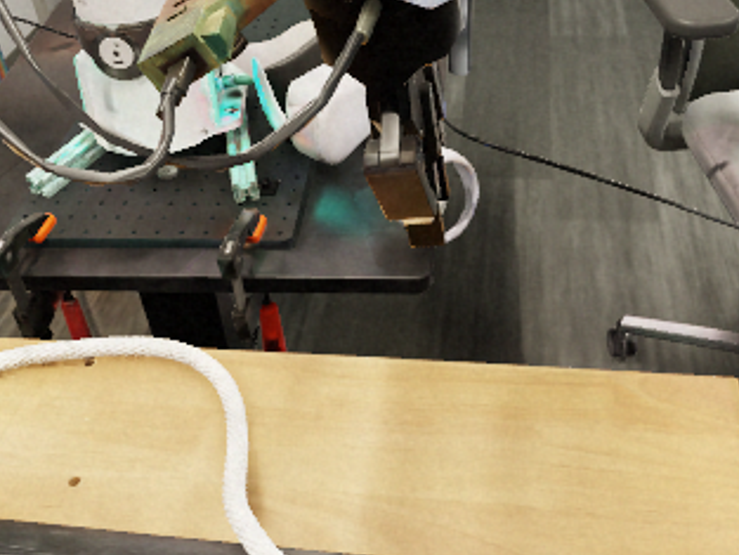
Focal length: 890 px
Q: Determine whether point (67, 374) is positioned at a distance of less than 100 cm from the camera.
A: Yes
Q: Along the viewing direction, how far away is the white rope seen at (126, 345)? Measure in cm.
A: About 79.3 cm
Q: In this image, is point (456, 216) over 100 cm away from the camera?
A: Yes
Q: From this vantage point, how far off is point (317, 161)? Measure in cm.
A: About 103.4 cm
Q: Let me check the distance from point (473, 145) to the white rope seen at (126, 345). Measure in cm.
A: About 173.6 cm
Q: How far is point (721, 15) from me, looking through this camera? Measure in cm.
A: About 116.4 cm
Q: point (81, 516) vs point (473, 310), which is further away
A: Point (473, 310)
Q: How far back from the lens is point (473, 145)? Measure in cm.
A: About 240.4 cm
